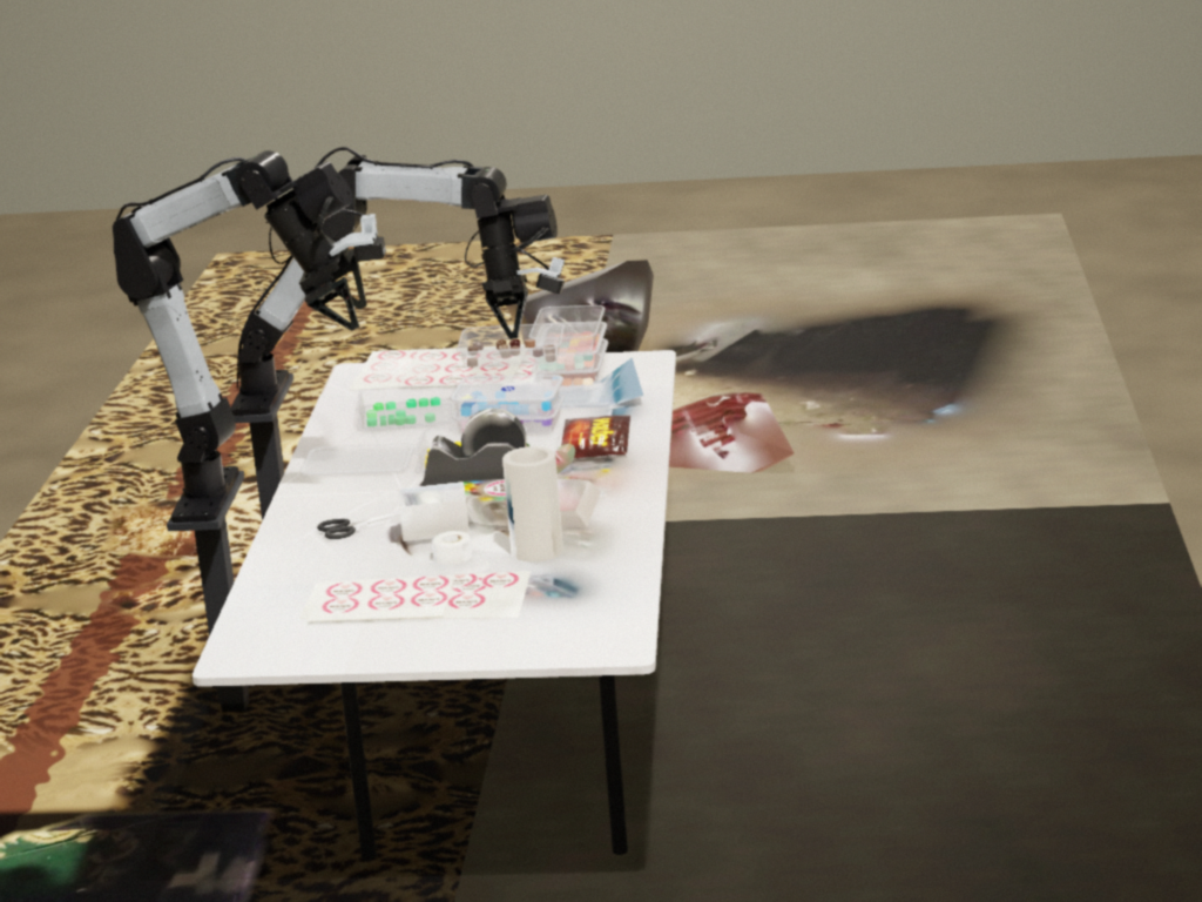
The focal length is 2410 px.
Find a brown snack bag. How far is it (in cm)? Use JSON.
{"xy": [581, 436], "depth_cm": 390.0}
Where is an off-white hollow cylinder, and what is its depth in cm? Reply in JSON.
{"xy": [535, 531], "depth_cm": 346.7}
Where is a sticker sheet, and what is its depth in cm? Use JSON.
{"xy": [505, 592], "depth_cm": 339.2}
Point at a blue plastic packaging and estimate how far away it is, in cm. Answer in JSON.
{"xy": [623, 390], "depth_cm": 406.8}
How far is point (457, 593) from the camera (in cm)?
340.0
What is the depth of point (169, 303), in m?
3.633
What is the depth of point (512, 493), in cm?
345.8
